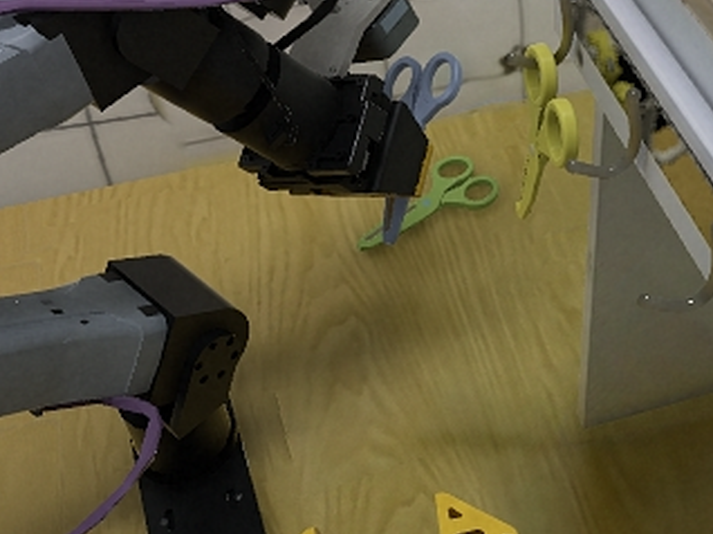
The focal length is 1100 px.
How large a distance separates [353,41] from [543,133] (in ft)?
0.492

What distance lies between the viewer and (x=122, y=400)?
642mm

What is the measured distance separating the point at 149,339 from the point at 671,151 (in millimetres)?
327

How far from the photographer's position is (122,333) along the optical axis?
0.620 meters

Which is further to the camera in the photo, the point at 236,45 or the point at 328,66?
the point at 328,66

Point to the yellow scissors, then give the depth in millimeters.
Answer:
(545, 142), 529 millimeters

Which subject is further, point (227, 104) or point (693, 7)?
point (227, 104)

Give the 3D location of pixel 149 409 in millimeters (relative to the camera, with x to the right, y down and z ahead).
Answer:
(-117, 80, 644)

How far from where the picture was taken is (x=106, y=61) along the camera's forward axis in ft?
1.657

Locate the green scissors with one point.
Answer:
(451,194)

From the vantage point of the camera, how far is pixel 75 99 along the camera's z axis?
50.4cm

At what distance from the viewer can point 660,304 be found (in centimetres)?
40.6

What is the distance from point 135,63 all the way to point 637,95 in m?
0.229

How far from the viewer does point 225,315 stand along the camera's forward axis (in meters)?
0.664

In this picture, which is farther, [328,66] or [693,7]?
[328,66]

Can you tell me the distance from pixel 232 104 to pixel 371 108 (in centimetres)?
7.8

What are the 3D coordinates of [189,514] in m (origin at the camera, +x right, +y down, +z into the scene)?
(-0.104, 0.155, 0.720)

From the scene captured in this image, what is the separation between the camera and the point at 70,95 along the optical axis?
1.643ft

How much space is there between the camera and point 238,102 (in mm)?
582
